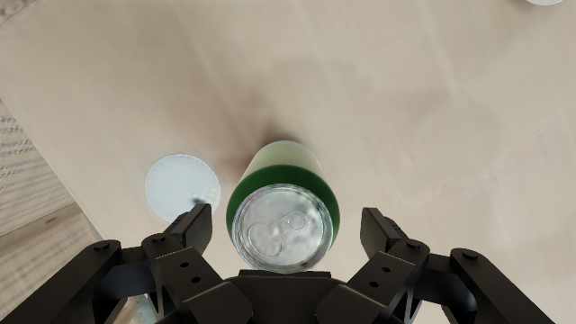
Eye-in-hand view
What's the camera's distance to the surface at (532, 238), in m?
0.261 m

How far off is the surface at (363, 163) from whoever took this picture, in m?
0.244 m

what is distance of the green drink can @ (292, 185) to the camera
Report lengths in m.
0.131 m

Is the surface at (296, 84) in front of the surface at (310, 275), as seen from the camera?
no

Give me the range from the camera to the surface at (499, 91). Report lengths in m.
0.230 m

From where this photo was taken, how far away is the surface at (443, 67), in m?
0.225 m

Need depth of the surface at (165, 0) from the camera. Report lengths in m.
0.214 m

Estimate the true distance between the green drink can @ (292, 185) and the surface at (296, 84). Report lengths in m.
0.126 m

